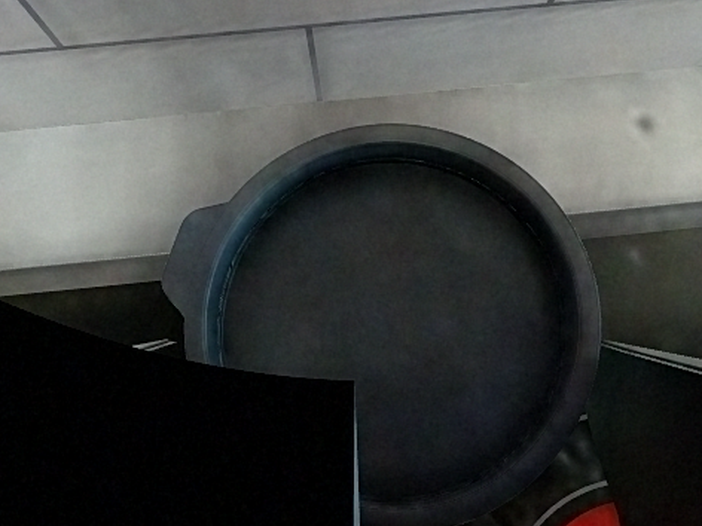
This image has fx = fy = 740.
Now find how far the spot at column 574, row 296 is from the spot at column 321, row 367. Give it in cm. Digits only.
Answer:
4.1
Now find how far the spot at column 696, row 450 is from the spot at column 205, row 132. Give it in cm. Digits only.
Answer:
13.2
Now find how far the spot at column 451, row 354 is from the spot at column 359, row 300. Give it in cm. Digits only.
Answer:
1.7
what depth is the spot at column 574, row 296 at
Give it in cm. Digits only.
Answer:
11.3
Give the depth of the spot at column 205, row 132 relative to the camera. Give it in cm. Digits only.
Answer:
18.1
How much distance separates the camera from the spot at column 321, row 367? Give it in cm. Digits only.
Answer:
11.8
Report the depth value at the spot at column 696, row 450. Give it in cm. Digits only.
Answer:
8.9
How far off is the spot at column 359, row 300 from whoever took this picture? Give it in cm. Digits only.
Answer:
12.0
